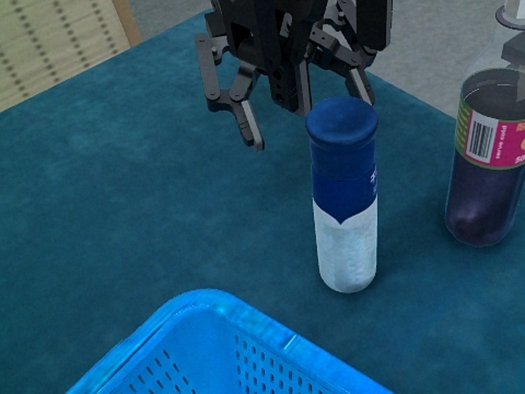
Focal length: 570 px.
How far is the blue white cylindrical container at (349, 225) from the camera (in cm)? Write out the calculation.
Actual size ~ 4.9 cm
Edges: (315, 225), (377, 225)
Apparent size = 377 - 315 = 62 px
Distance = focal length * actual size / apparent size = 570 * 4.9 / 62 = 45.0 cm
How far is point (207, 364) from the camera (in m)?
0.401
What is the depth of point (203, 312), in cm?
37.7
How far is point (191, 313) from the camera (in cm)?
37.7
